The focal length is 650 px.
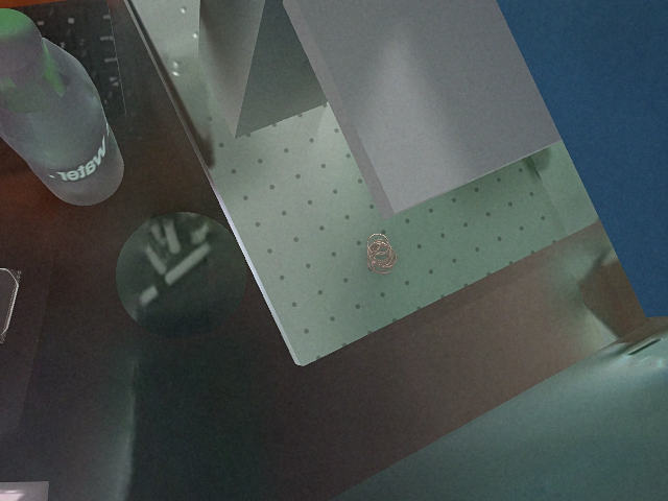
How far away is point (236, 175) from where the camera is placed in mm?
552

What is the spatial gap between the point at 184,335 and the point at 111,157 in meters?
0.15

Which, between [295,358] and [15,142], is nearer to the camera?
[15,142]

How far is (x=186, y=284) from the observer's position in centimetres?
53.3

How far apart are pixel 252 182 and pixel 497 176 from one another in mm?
226

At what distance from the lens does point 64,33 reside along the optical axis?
547 millimetres

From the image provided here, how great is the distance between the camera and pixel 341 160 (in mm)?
574

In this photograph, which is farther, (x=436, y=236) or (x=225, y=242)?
(x=436, y=236)

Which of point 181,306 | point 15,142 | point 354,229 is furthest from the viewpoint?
point 354,229

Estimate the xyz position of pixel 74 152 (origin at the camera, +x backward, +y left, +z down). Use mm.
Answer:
(-404, 160, -60)

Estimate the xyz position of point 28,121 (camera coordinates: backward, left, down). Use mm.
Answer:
(-354, 165, -70)

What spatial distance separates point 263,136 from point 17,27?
0.27 meters

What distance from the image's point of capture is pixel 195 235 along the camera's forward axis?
540mm

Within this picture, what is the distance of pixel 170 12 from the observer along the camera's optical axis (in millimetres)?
559

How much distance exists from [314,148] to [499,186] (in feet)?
0.57

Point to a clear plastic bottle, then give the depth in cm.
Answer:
[82, 138], 39.5 cm

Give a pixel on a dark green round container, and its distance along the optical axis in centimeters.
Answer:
[170,300], 52.9 centimeters

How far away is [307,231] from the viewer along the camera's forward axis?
1.834ft

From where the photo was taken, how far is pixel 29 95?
0.34 meters
